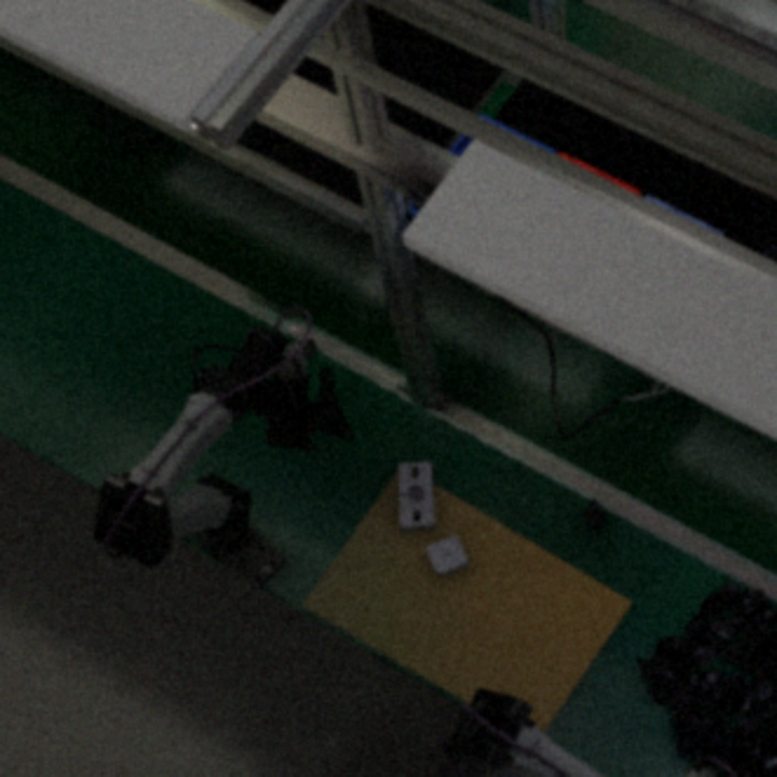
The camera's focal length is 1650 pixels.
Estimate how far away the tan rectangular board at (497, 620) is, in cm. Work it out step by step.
Real size ≈ 44.2 cm
Opposite edges: (352, 535), (584, 672)
Size in pixels = sqrt((584 - 352)^2 + (672 - 535)^2) = 269 px
Depth = focal length * real size / size in pixels = 1650 * 44.2 / 269 = 271.1 cm
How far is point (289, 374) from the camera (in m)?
2.593
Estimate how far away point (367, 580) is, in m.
2.666
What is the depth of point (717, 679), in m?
2.559
